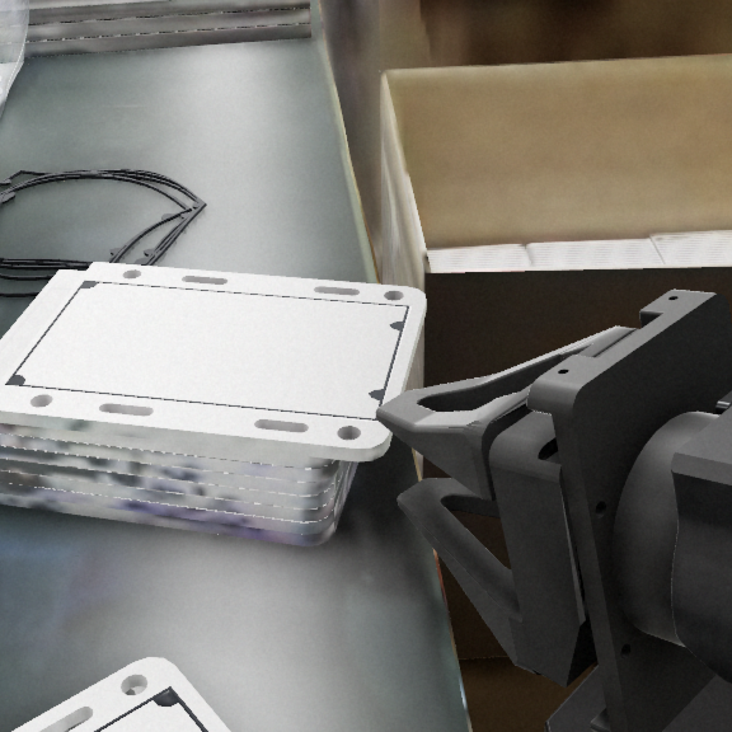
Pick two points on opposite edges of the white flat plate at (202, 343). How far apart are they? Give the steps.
Real span ≈ 13.3 cm
Edges: (47, 334), (389, 362)
Span in the image = √((389 - 47)² + (362 - 334)²) = 343 px
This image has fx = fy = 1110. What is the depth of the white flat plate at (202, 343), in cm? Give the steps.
Depth = focal length × real span / span in the image = 1110 × 13.3 / 343 = 43.0 cm
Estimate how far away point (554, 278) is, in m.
0.819
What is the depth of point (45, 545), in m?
0.398
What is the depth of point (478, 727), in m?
1.130
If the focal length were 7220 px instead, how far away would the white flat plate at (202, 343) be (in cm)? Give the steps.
Depth = focal length × real span / span in the image = 7220 × 13.3 / 343 = 280.0 cm
